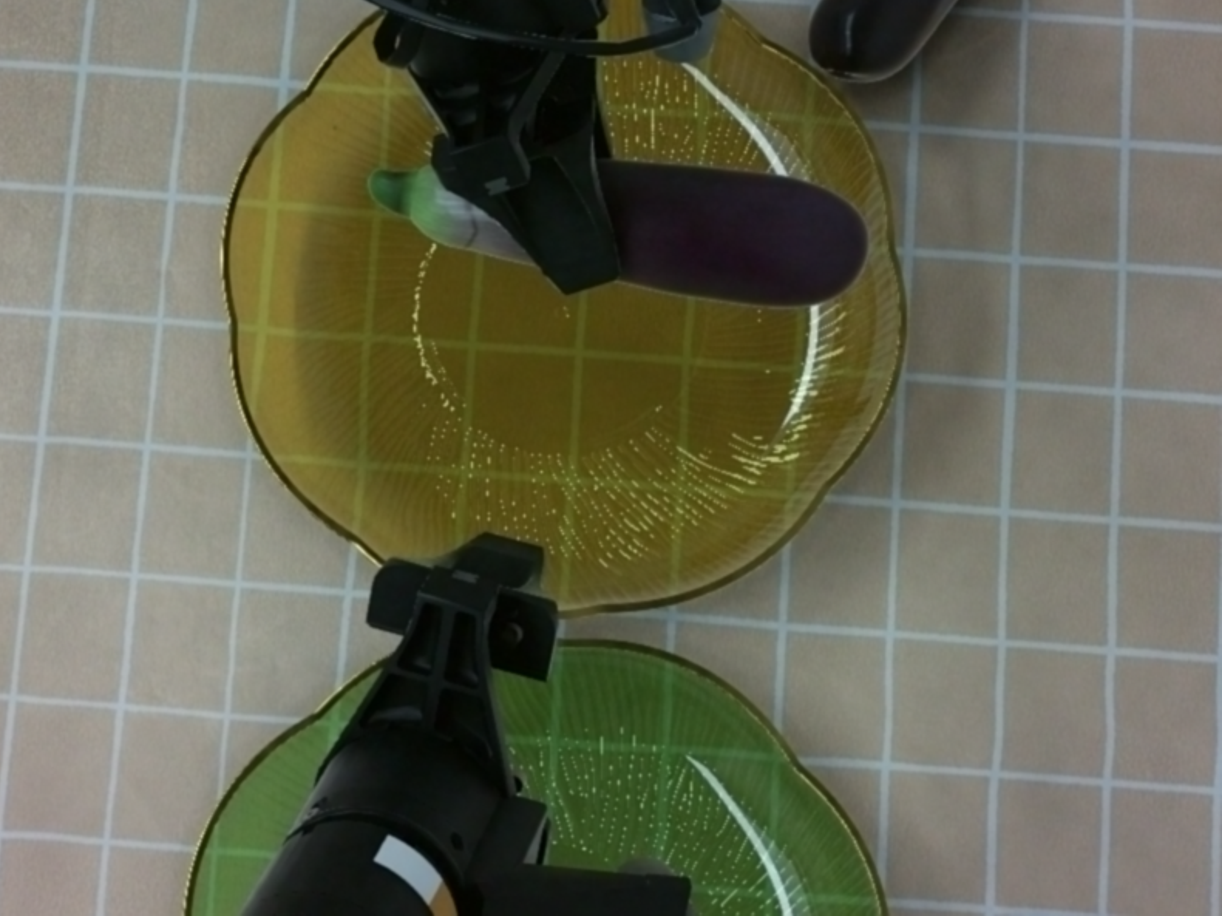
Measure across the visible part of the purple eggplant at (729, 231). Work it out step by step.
True size ≈ 4.5 cm
Endpoints: (722, 302), (736, 168)
Size in the image = √((736 - 722)² + (302 - 168)²) = 135 px
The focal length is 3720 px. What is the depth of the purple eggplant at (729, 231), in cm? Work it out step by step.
Distance = focal length · true size / size in the image = 3720 · 4.5 / 135 = 124.0 cm
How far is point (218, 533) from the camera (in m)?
1.36
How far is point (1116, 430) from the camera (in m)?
1.37
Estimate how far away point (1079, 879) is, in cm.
132.1
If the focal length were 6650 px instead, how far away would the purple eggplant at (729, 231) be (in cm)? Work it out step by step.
Distance = focal length · true size / size in the image = 6650 · 4.5 / 135 = 221.7 cm
